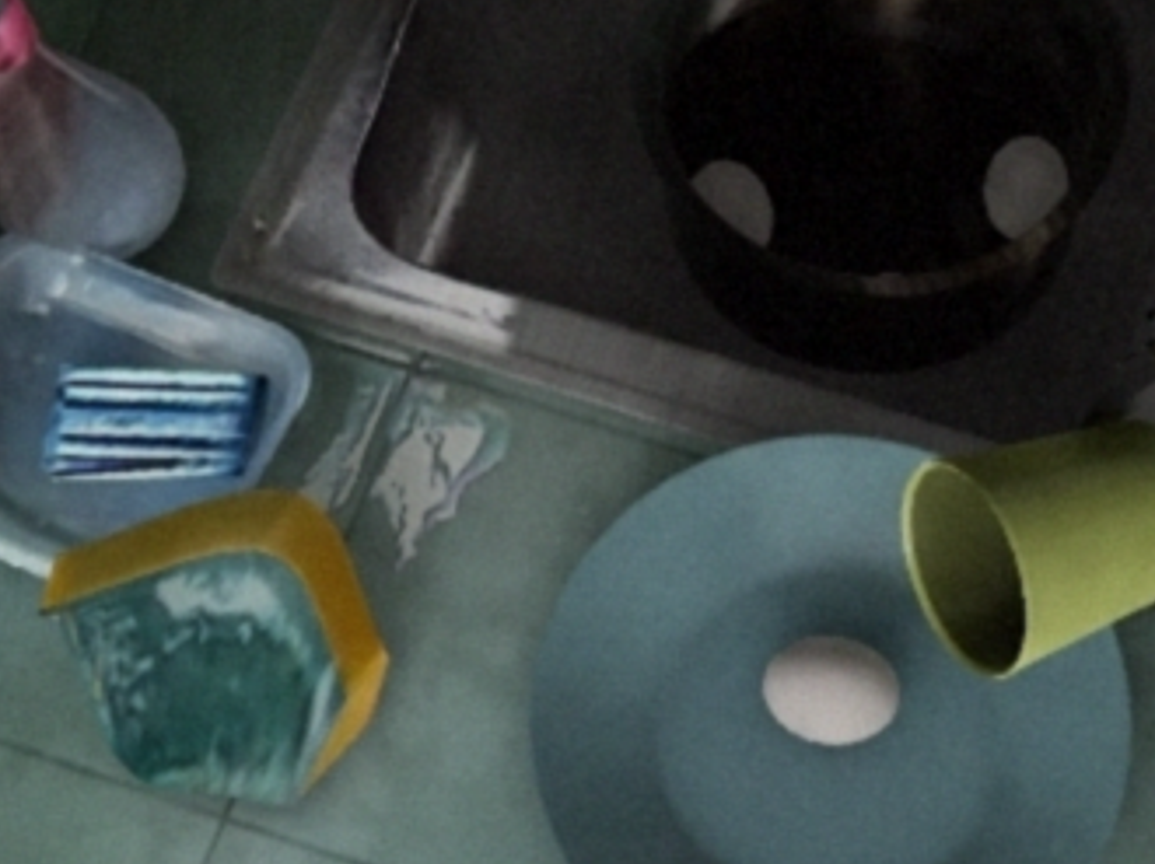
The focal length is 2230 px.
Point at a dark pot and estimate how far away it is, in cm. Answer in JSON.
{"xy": [838, 99], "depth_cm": 115.4}
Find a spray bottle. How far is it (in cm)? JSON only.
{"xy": [36, 155], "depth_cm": 89.2}
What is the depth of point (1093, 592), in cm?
78.0
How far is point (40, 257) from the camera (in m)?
0.94
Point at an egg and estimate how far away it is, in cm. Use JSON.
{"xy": [813, 669], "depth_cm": 86.0}
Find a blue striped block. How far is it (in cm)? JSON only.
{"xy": [162, 414], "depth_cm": 92.0}
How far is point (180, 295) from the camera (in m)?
0.93
